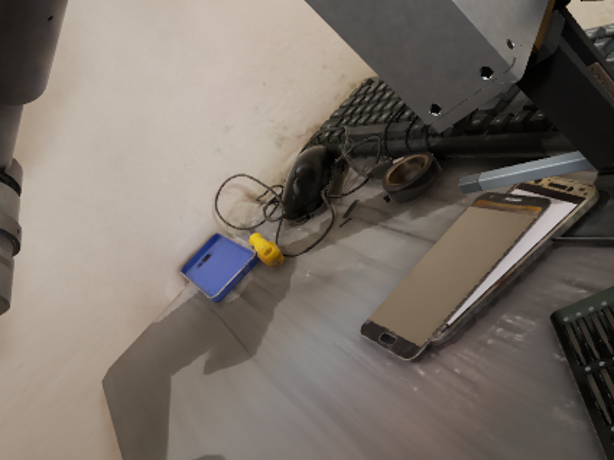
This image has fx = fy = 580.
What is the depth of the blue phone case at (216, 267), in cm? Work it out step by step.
Physical size: about 7.2 cm
Opposite edges: (197, 288), (240, 243)
Size in the image = sqrt((240 - 197)^2 + (288 - 243)^2) = 62 px
Distance = focal length * physical size / size in the image = 580 * 7.2 / 62 = 67.4 cm
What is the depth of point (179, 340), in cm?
61.2
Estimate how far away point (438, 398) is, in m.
0.334
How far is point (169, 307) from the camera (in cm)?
69.3
